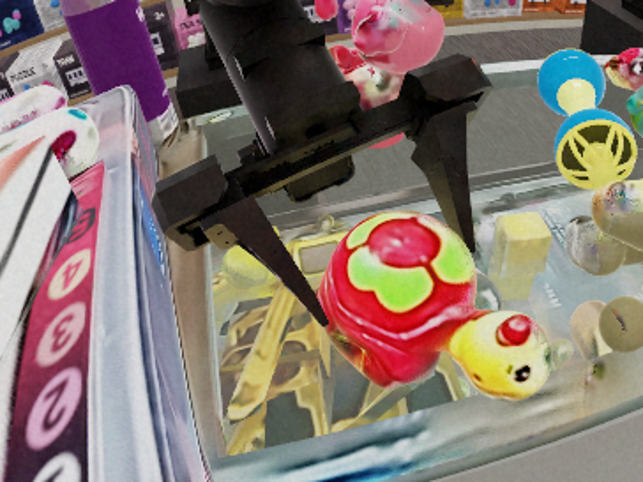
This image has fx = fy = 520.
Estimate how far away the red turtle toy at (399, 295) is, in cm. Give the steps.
Physical size ≈ 11.1 cm
Edges: (342, 238), (506, 402)
Apparent size = √((506 - 342)² + (402 - 238)²) = 232 px
Distance from the camera = focal length · physical size / apparent size = 520 · 11.1 / 232 = 24.9 cm
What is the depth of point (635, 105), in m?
0.374
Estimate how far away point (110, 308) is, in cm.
21.4
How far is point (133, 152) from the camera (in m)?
0.307
